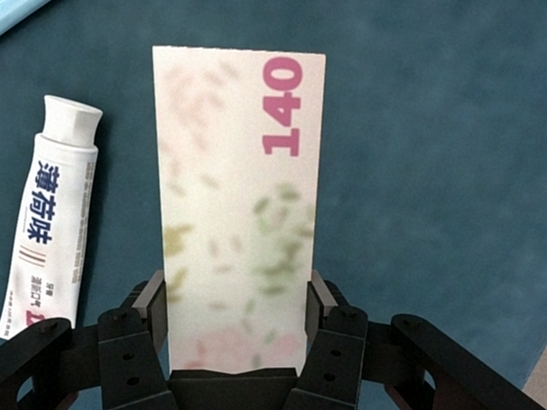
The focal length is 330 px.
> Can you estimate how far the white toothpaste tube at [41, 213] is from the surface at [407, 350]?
About 21.2 cm.
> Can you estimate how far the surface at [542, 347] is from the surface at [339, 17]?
About 31.5 cm.
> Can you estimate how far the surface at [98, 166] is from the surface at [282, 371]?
About 20.3 cm.
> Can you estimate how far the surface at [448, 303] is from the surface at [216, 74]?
About 25.7 cm.
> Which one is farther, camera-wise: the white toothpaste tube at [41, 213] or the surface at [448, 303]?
The surface at [448, 303].
